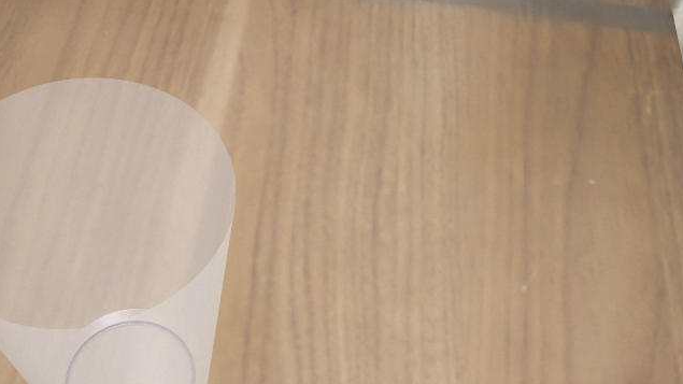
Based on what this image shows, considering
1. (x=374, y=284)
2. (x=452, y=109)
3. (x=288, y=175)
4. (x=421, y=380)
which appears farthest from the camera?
(x=452, y=109)

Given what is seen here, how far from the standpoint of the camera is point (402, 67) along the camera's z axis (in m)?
0.38

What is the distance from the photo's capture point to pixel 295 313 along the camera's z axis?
11.92 inches

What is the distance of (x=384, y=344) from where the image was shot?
299 millimetres

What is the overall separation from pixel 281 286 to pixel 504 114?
134 millimetres

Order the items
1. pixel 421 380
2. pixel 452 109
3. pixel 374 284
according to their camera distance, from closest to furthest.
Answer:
pixel 421 380, pixel 374 284, pixel 452 109

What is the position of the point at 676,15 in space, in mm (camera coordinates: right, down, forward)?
(281, -148, 692)

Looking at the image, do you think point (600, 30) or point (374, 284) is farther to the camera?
point (600, 30)

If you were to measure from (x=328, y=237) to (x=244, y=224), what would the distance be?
0.03 meters

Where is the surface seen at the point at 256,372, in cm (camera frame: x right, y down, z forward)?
(-3.0, 6.3, 28.8)

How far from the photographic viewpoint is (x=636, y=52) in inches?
15.90

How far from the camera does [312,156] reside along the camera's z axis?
1.132ft

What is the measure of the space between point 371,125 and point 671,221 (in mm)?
133

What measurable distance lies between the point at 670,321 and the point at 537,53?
144 millimetres

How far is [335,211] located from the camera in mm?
331

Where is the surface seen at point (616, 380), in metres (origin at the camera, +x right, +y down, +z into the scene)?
(0.101, 0.069, 0.301)

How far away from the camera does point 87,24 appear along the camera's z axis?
1.229 ft

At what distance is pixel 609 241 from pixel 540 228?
0.03 m

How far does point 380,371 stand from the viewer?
0.29 m

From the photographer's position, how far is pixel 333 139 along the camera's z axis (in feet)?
1.15

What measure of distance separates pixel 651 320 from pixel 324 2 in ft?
0.68

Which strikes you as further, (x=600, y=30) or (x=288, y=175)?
(x=600, y=30)

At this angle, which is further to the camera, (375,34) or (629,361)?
(375,34)
